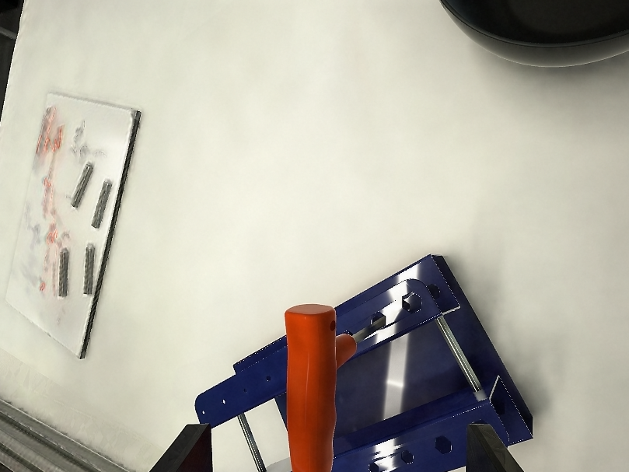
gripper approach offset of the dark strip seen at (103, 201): 30.9cm
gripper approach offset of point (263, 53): 24.1cm
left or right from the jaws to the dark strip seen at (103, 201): left
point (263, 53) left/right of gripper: left
